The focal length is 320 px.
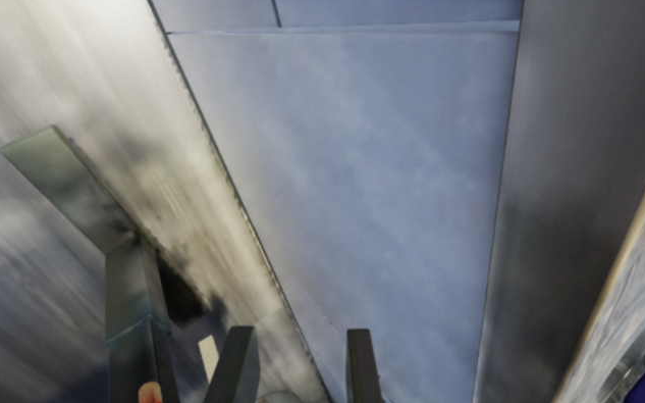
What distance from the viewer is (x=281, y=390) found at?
1.493 m

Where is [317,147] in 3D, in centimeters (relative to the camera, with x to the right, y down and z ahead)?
(-0.4, -4.4, 25.6)

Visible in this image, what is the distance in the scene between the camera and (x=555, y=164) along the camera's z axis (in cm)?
8.9

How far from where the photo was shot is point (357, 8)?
14.5 cm

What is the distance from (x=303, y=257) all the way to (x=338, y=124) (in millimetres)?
334

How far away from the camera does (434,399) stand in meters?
0.301

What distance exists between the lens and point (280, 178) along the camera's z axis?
0.396 metres

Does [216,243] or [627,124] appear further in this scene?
[216,243]

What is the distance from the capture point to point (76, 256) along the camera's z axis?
80.9 cm

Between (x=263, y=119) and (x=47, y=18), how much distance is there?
59.7 centimetres

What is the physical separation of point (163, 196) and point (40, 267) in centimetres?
32.4

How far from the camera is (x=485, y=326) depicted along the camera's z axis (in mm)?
153

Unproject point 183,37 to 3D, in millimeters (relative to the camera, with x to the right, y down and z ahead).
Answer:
(-213, -252, 488)

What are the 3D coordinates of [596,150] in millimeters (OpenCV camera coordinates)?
(68, -13, 79)

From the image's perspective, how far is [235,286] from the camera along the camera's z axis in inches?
43.51

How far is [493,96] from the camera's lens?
10.9 cm

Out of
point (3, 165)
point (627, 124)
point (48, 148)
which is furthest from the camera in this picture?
point (3, 165)

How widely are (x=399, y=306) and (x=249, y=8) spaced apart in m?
0.266

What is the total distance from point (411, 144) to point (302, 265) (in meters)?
0.424

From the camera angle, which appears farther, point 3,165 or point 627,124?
point 3,165

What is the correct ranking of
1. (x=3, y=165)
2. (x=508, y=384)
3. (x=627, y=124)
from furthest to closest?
(x=3, y=165)
(x=508, y=384)
(x=627, y=124)

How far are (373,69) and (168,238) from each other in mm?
905

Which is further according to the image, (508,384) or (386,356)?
(386,356)
